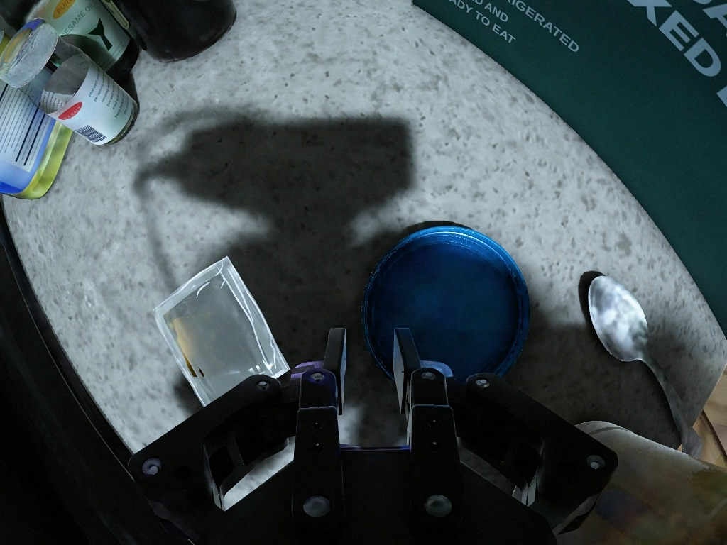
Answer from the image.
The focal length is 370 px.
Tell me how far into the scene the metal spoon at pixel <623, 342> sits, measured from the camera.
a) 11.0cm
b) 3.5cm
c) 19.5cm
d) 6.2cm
c

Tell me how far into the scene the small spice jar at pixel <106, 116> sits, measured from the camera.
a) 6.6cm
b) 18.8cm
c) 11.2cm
b

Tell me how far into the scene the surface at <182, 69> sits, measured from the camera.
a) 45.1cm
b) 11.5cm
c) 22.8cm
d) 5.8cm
c

